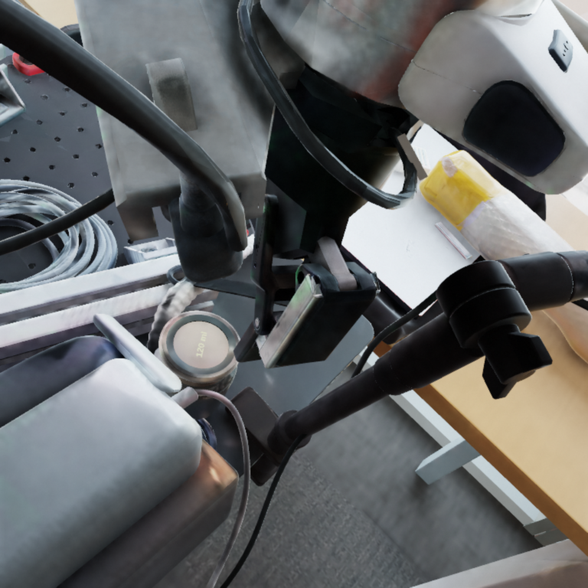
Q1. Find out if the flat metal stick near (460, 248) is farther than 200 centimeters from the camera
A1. No

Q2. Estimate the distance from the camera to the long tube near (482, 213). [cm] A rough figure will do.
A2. 66

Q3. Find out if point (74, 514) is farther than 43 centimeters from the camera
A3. No

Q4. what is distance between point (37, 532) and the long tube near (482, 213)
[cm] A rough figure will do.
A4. 56

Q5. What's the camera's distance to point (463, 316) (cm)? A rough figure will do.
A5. 25

